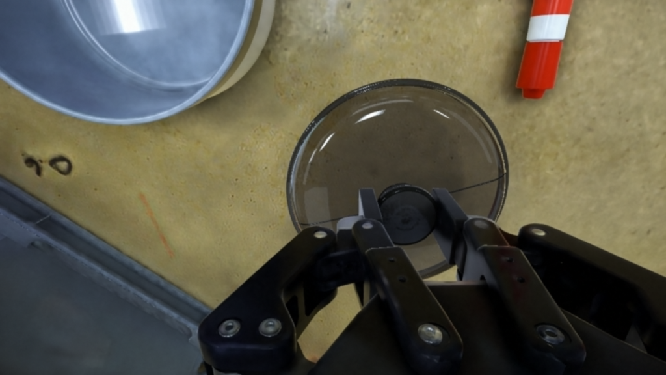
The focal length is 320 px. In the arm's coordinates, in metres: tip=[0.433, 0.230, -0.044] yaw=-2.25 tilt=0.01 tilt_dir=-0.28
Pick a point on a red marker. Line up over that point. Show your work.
Red marker: pixel (547, 26)
Where the gripper would land: (388, 177)
Offset right in the image ≈ 0.072 m
Offset up in the image ≈ 0.084 m
Image right, in the arm's axes = (cos(yaw), sin(yaw)) = (cos(-2.25), sin(-2.25)) = (-0.628, -0.778)
Image up, in the arm's axes = (-sin(yaw), cos(yaw)) = (0.778, -0.628)
Move = offset right · image right + offset up · image up = 0.072 · (-0.628, -0.778) + 0.084 · (0.778, -0.628) = (0.020, -0.109) m
Goal = tip + move = (0.433, 0.230) + (0.020, -0.109) = (0.453, 0.121) m
Distance to move = √(0.020² + (-0.109)²) = 0.111 m
Lined up before moving (within 0.02 m)? 0.111 ≥ 0.02, so no
